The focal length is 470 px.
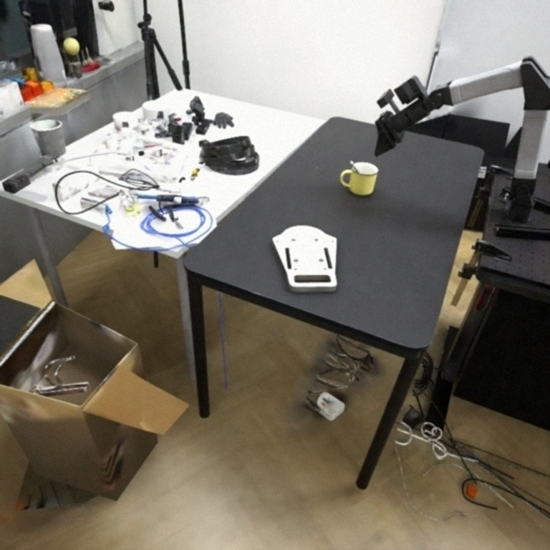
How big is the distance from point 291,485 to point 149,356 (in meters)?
0.795

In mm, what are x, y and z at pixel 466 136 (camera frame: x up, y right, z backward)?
(805, 1113, -2726)

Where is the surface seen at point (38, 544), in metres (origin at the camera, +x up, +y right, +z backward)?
(-0.807, -0.708, -1.404)

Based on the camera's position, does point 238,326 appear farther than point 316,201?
Yes

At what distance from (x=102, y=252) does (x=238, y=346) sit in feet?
3.269

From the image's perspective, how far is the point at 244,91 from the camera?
2.936 metres

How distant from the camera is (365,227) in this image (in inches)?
58.63

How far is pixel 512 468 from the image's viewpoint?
5.481 ft

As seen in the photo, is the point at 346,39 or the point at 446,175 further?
the point at 346,39

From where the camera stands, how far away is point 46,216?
2252 mm

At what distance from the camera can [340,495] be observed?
1.564 metres

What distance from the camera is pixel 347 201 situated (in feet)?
5.276

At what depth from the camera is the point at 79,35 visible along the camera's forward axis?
2.363m

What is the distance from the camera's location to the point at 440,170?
1831 mm

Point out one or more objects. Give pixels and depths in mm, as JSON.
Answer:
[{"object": "black hoops", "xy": [233, 172], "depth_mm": 1748}, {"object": "yellow mug", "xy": [356, 183], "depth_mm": 1614}, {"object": "black hoop", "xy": [208, 149], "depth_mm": 1742}]

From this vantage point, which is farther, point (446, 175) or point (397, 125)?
point (446, 175)

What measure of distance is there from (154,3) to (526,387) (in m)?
2.784

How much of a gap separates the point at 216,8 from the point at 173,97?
0.727 metres
